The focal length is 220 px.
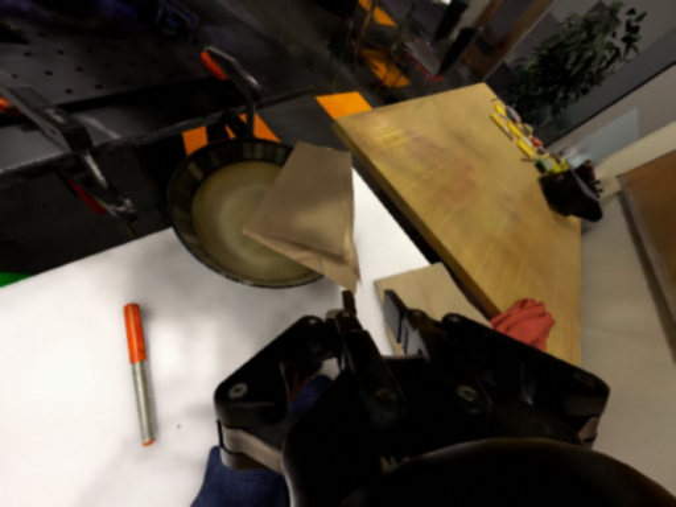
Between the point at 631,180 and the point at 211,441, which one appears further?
the point at 631,180

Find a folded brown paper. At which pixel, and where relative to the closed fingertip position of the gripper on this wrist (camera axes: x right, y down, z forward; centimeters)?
(308, 207), offset (-5.5, -8.8, 7.2)

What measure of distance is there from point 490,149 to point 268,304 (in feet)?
3.701

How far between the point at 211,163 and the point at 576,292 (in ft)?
3.635

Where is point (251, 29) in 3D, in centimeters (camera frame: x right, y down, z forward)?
(-16.4, -42.5, 40.9)

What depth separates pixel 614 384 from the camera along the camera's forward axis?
499 mm

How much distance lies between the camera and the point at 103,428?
20.1 centimetres

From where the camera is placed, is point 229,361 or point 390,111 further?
point 390,111

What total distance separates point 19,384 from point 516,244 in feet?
3.298

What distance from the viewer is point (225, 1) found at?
40.8 centimetres

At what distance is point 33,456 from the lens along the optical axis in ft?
0.591

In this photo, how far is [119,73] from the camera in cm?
24.7

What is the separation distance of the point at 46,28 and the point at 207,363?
40.5cm

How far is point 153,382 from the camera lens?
0.227 metres

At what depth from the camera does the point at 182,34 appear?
1.007 feet

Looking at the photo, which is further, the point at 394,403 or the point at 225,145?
the point at 225,145

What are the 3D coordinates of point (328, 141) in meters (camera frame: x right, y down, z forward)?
(-0.075, -0.848, 1.638)

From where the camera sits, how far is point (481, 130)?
998mm
